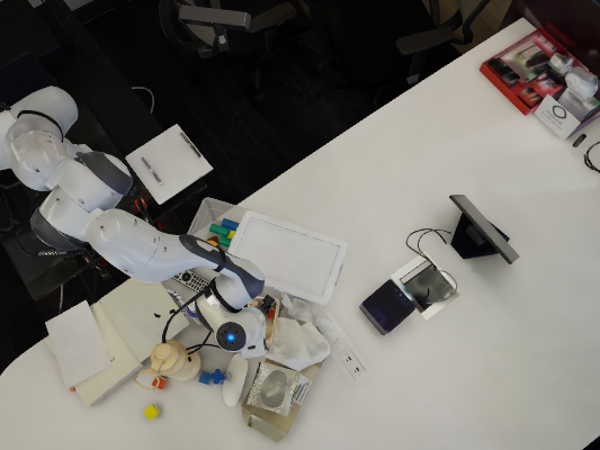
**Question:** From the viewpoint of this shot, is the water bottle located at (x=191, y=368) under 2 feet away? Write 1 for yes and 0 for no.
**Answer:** 0

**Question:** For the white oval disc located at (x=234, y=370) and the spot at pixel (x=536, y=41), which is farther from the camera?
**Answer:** The spot at pixel (x=536, y=41).

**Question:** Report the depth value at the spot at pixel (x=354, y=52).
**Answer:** Approximately 7.0 feet.

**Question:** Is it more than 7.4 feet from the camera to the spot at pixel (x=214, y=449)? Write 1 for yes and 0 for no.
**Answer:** 0

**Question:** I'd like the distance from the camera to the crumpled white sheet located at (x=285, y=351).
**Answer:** Approximately 4.5 feet.

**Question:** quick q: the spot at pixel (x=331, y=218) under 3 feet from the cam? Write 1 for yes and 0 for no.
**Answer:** 0

